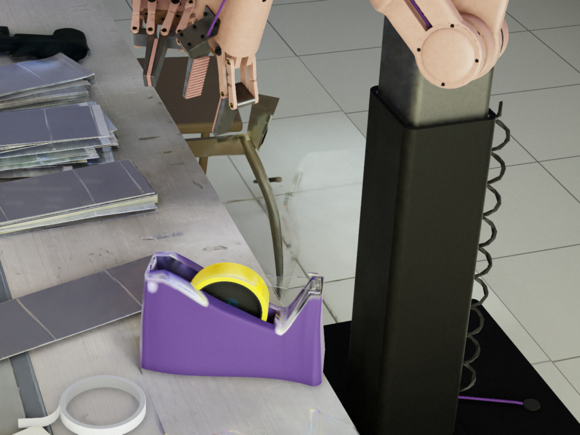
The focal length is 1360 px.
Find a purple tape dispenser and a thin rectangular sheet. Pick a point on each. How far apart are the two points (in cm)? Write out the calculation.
Purple tape dispenser: at (230, 333), depth ≈ 145.0 cm
Thin rectangular sheet: at (12, 76), depth ≈ 204.3 cm
Offset in the image plane ≈ 48.7 cm
Depth offset = 204.3 - 145.0 = 59.3 cm
Total distance = √(offset in the image plane² + depth offset²) = √(48.7² + 59.3²) = 76.7 cm
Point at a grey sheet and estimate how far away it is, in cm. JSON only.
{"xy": [124, 175], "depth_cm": 180.6}
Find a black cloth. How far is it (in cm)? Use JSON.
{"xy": [16, 45], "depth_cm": 215.5}
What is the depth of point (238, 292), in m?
1.459
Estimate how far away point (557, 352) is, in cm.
292.1
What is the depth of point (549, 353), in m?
2.918
